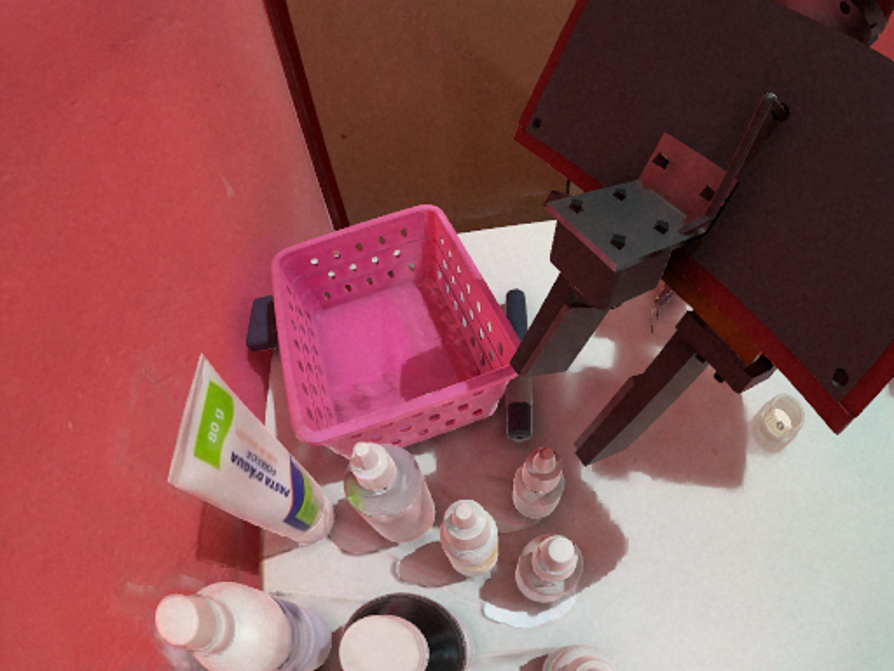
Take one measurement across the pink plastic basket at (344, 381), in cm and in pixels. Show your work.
True size ≈ 12.3 cm
Edges: (283, 368), (495, 297)
Size in the image = √((495 − 283)² + (368 − 297)²) = 224 px
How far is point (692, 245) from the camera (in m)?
0.112
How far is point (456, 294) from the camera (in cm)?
30.9
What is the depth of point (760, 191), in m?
0.094
